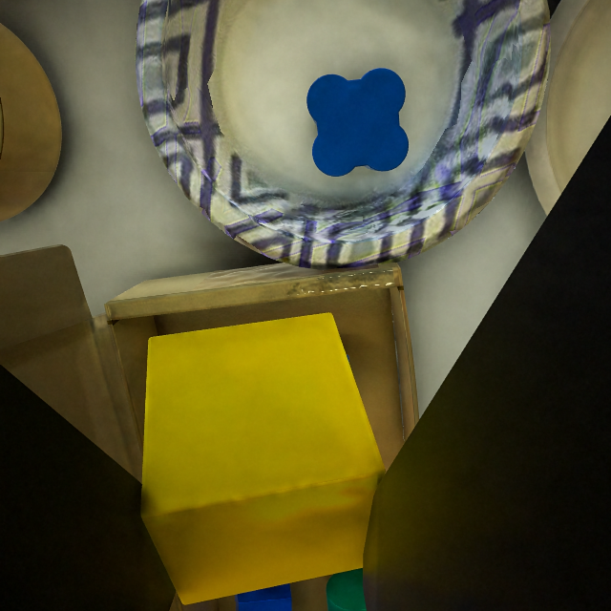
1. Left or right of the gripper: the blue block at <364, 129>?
Looks like right.
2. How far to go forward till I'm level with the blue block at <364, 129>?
12.5 centimetres more.
